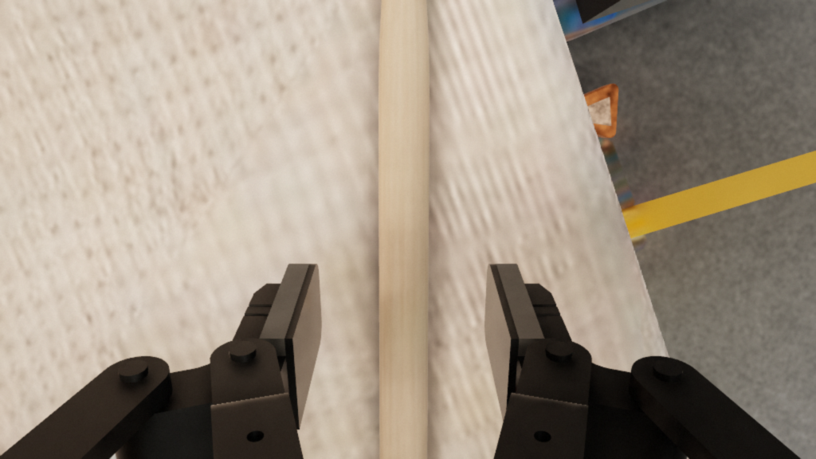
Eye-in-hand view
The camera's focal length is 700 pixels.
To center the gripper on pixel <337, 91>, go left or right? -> Going by the photo, left.
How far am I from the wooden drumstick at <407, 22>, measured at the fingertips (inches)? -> approx 3.9 in
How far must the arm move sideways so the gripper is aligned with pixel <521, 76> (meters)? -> My estimate is 0.040 m to the right.
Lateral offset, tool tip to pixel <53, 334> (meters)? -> Estimate: 0.126 m to the left.
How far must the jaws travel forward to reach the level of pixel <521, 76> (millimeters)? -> Close to 92 mm.
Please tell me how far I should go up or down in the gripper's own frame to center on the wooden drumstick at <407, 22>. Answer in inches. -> It's 2.3 in up.
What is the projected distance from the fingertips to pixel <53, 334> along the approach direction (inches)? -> 2.7 in more.
